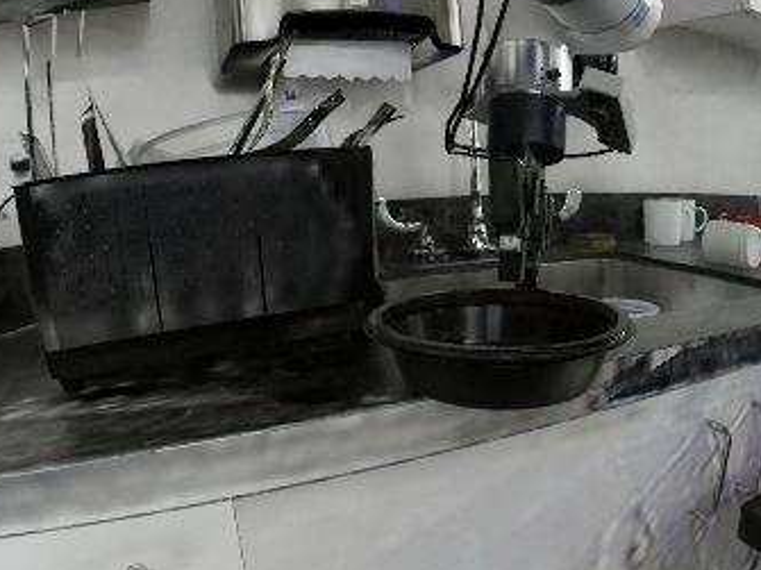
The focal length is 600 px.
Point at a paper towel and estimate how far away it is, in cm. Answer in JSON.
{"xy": [380, 53], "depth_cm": 76.5}
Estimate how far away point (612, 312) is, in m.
0.378
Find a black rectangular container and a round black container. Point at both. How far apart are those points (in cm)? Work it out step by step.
Black rectangular container: pixel (166, 237), depth ≈ 37.6 cm
Round black container: pixel (546, 366), depth ≈ 32.0 cm
Difference in the image plane ≈ 24.4 cm
Depth difference = 37.6 - 32.0 = 5.6 cm
Straight-line distance = √(difference in the image plane² + depth difference²) = √(24.4² + 5.6²) = 25.0 cm
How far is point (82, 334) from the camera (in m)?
0.375
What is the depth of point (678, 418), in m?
0.480
